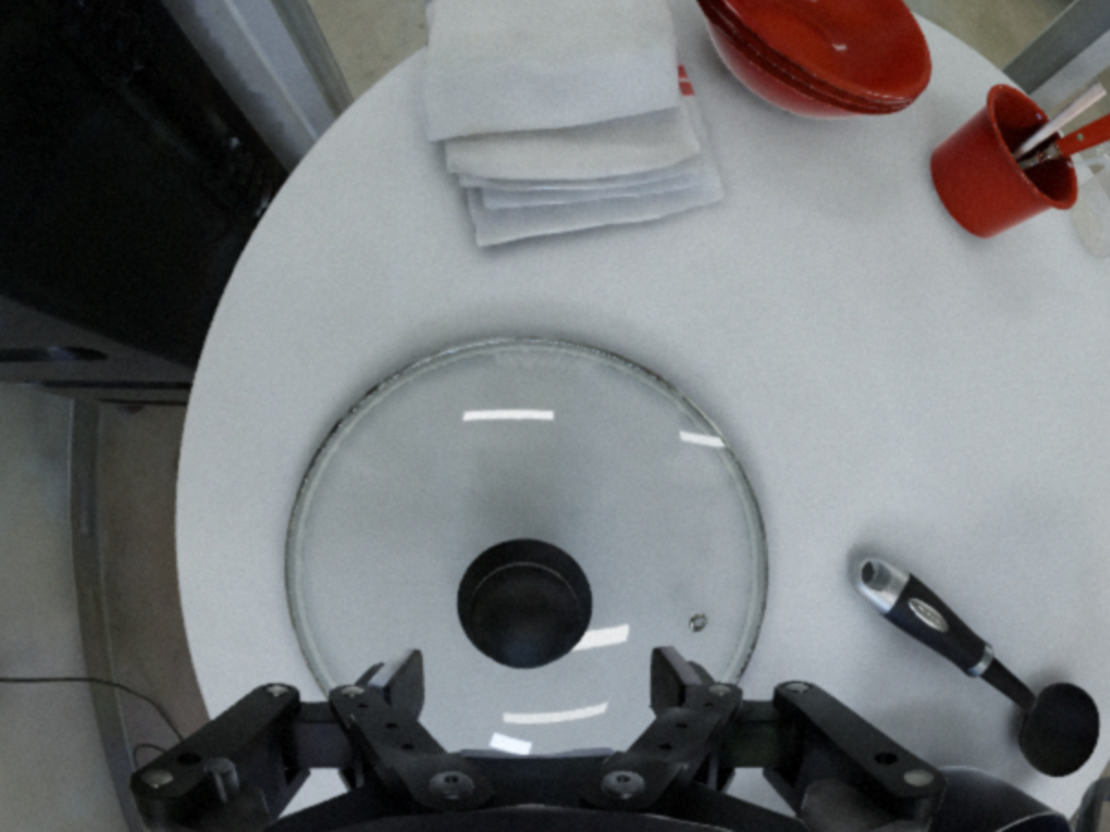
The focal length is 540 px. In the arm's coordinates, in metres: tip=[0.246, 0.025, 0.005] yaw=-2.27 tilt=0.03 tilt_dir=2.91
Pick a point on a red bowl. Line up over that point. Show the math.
Red bowl: pixel (877, 37)
Where the gripper would land: (535, 636)
Error right in the picture: about 0.231 m
Error up in the picture: about 0.344 m
Picture right, in the arm's axes = (cos(yaw), sin(yaw)) = (cos(-2.27), sin(-2.27)) = (-0.644, -0.765)
Picture up, in the arm's axes = (-sin(yaw), cos(yaw)) = (0.765, -0.644)
Move = error right * picture right + error up * picture up = 0.231 * (-0.644, -0.765) + 0.344 * (0.765, -0.644) = (0.114, -0.398) m
Target = tip + move = (0.246, 0.025) + (0.114, -0.398) = (0.360, -0.373) m
Length of the move = sqrt(0.114^2 + (-0.398)^2) = 0.414 m
Already lined up (within 0.02 m)? 0.414 >= 0.02, so no
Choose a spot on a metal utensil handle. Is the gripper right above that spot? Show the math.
Metal utensil handle: pixel (1057, 122)
Where the gripper would land: (535, 636)
Error right in the picture: about 0.351 m
Error up in the picture: about 0.281 m
Picture right, in the arm's axes = (cos(yaw), sin(yaw)) = (cos(-2.27), sin(-2.27)) = (-0.644, -0.765)
Picture up, in the arm's axes = (-sin(yaw), cos(yaw)) = (0.765, -0.644)
Move = error right * picture right + error up * picture up = 0.351 * (-0.644, -0.765) + 0.281 * (0.765, -0.644) = (-0.011, -0.449) m
Target = tip + move = (0.246, 0.025) + (-0.011, -0.449) = (0.235, -0.424) m
Length of the move = sqrt((-0.011)^2 + (-0.449)^2) = 0.449 m
Lined up (within 0.02 m)? 0.449 >= 0.02, so no
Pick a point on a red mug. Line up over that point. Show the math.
Red mug: pixel (995, 179)
Where the gripper would land: (535, 636)
Error right in the picture: about 0.283 m
Error up in the picture: about 0.232 m
Picture right, in the arm's axes = (cos(yaw), sin(yaw)) = (cos(-2.27), sin(-2.27)) = (-0.644, -0.765)
Picture up, in the arm's axes = (-sin(yaw), cos(yaw)) = (0.765, -0.644)
Move = error right * picture right + error up * picture up = 0.283 * (-0.644, -0.765) + 0.232 * (0.765, -0.644) = (-0.005, -0.366) m
Target = tip + move = (0.246, 0.025) + (-0.005, -0.366) = (0.241, -0.341) m
Length of the move = sqrt((-0.005)^2 + (-0.366)^2) = 0.366 m
Already lined up (within 0.02 m)? 0.366 >= 0.02, so no
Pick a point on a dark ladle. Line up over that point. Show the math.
Dark ladle: pixel (901, 595)
Where the gripper would land: (535, 636)
Error right in the picture: about 0.201 m
Error up in the picture: about -0.010 m (measured in the arm's xy plane; from this camera angle, the point appears above the landing spot)
Picture right, in the arm's axes = (cos(yaw), sin(yaw)) = (cos(-2.27), sin(-2.27)) = (-0.644, -0.765)
Picture up, in the arm's axes = (-sin(yaw), cos(yaw)) = (0.765, -0.644)
Move = error right * picture right + error up * picture up = 0.201 * (-0.644, -0.765) + (-0.010) * (0.765, -0.644) = (-0.137, -0.147) m
Target = tip + move = (0.246, 0.025) + (-0.137, -0.147) = (0.109, -0.122) m
Length of the move = sqrt((-0.137)^2 + (-0.147)^2) = 0.201 m
Already lined up (within 0.02 m)? 0.201 >= 0.02, so no
